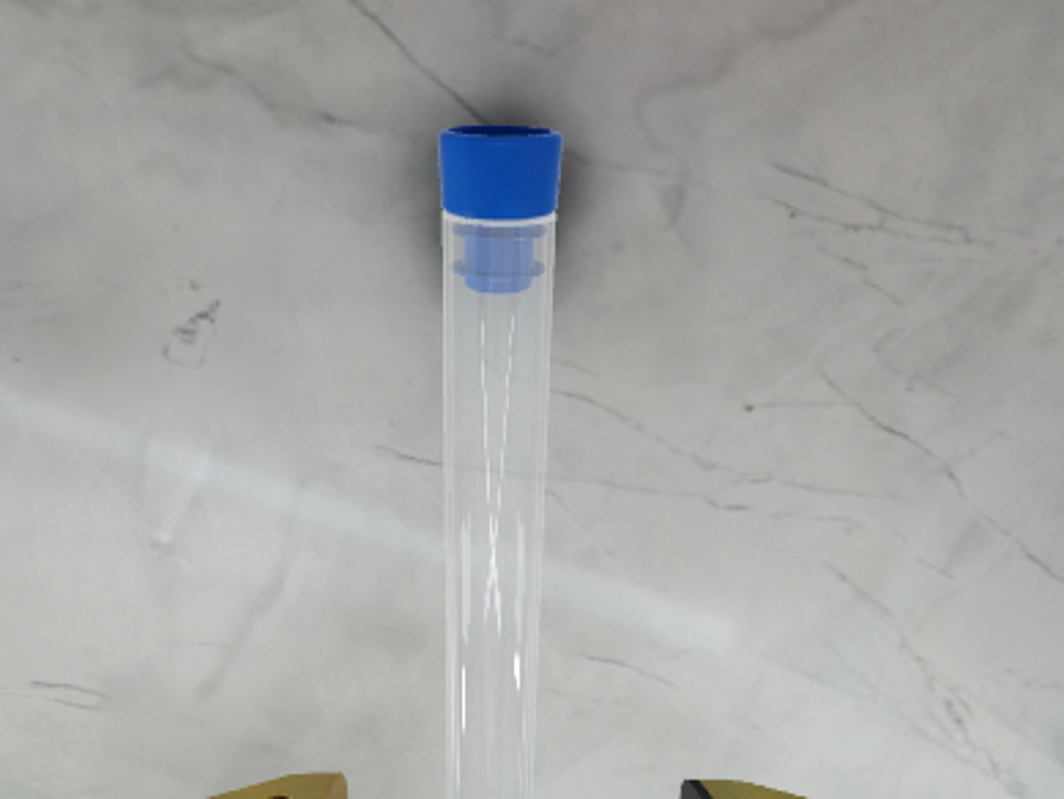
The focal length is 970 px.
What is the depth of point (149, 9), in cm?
12.6
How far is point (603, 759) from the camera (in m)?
0.181
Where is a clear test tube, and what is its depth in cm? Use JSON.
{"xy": [493, 417], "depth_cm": 13.4}
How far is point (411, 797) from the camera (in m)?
0.184
